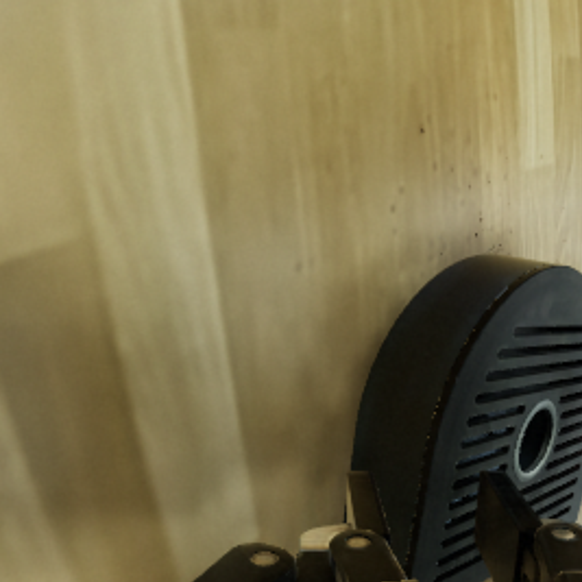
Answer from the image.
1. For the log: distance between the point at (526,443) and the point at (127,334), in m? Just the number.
0.190
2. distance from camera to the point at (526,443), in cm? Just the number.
25.9
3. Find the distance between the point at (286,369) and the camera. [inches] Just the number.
6.6
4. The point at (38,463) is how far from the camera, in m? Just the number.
0.125
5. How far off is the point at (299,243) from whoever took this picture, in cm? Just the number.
16.4
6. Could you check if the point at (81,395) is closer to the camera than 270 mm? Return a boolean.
true
